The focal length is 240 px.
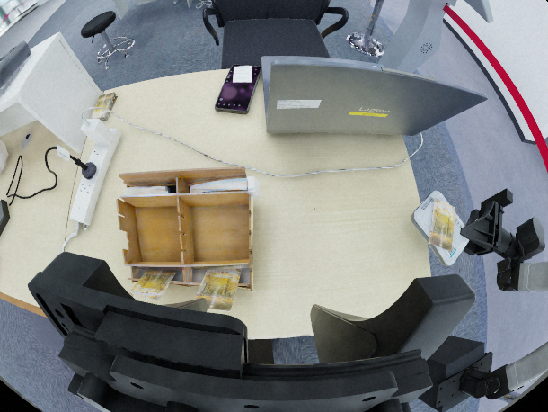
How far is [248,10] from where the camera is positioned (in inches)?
40.19

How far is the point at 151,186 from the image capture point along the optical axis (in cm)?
31.9

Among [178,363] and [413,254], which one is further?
[413,254]

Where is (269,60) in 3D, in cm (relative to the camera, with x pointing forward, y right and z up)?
(52.3, -1.0, 36.9)

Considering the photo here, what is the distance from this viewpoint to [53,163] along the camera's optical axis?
1.434 ft

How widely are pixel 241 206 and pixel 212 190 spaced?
5.6cm

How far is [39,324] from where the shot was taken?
882 mm

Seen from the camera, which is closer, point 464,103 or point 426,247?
point 464,103

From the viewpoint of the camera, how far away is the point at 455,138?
55.69 inches

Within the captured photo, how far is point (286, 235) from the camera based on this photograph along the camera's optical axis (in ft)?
1.360

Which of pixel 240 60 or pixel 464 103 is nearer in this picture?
pixel 464 103

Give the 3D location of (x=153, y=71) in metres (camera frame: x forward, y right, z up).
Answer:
(1.464, -0.938, 1.045)

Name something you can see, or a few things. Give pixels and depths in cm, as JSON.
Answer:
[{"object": "grey card reader", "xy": [444, 255], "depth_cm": 32.5}, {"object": "white charger", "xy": [99, 137], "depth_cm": 38.9}, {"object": "grey laptop", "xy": [295, 82], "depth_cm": 26.4}, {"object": "brown wooden compartment box", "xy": [187, 226], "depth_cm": 33.7}, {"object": "black phone", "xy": [235, 103], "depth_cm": 47.9}, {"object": "white power strip", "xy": [83, 192], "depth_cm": 39.1}]

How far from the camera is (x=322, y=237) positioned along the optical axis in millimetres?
416

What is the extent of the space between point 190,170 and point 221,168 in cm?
4.1

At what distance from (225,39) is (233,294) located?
1.167 metres

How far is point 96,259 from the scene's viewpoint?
50 mm

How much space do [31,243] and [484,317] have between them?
2.271 metres
